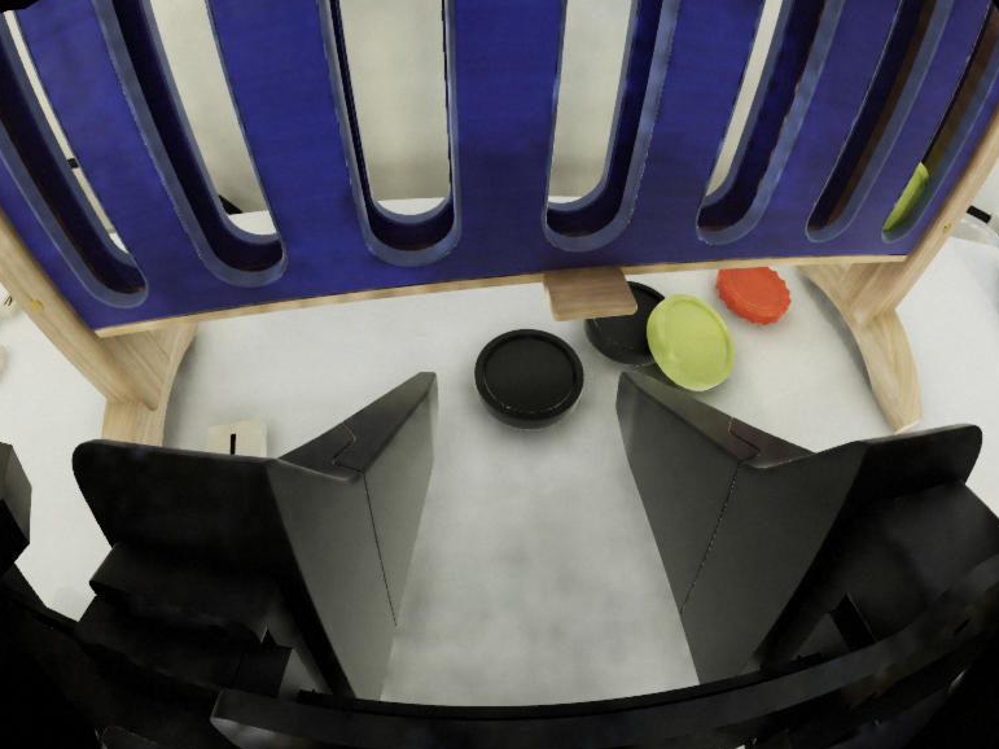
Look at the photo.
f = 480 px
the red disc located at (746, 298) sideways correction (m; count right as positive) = 0.087
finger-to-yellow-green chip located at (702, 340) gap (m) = 0.068
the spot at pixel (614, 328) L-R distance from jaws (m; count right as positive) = 0.032
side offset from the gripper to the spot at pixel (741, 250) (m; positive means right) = 0.053
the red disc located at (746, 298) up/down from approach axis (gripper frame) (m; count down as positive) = -0.008
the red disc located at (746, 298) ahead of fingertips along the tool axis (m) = 0.055
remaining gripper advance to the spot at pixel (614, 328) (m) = 0.042
